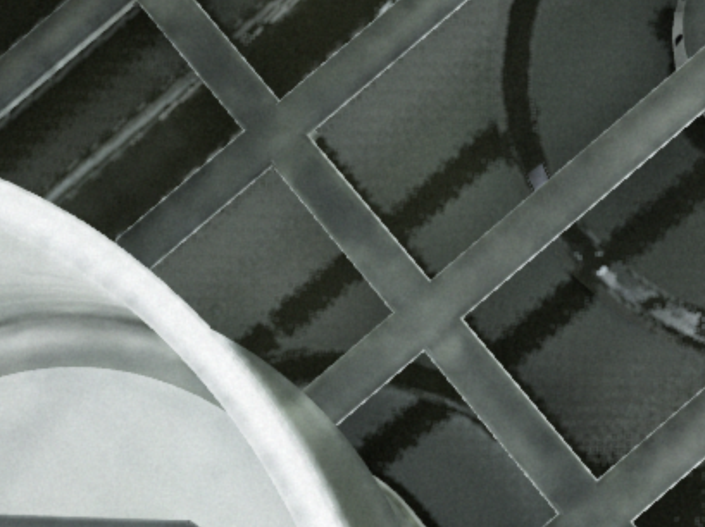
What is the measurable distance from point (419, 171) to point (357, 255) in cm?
7.0

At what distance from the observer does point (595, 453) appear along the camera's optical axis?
1.008 feet

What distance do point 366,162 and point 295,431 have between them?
0.176 meters

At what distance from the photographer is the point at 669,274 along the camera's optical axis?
305 mm

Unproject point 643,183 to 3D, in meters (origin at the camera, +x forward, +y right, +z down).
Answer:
(0.310, 0.071, -0.019)

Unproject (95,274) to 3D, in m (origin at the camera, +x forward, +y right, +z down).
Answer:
(0.140, -0.027, 0.001)

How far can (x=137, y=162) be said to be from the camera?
33.0cm

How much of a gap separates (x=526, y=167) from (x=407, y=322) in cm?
7.9

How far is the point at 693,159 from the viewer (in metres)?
0.309

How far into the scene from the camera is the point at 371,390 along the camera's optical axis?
0.258 m

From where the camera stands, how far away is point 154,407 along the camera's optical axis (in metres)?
0.219

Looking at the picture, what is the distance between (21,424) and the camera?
224mm

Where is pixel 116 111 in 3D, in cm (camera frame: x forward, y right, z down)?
(32.7, -5.9, -3.8)

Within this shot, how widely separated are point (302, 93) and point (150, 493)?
0.307 ft

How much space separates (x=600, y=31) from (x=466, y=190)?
5.2cm

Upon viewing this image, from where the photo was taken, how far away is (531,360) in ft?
1.029

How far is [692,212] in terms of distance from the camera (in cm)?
30.7

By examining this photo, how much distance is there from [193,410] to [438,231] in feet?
0.399
